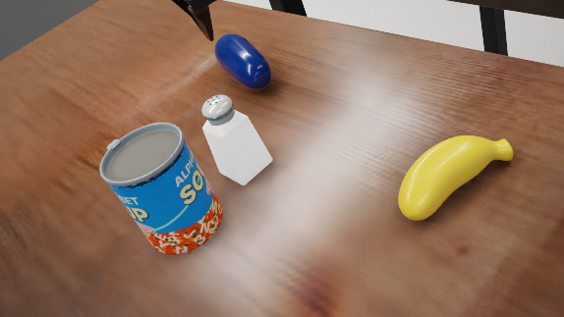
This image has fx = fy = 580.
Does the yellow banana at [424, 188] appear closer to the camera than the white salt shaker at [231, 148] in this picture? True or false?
True.
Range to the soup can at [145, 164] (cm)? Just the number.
42.6
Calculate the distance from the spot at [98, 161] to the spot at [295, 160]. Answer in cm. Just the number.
22.9
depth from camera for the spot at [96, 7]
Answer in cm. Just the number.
98.2
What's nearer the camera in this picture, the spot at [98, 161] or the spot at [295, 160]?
spot at [295, 160]
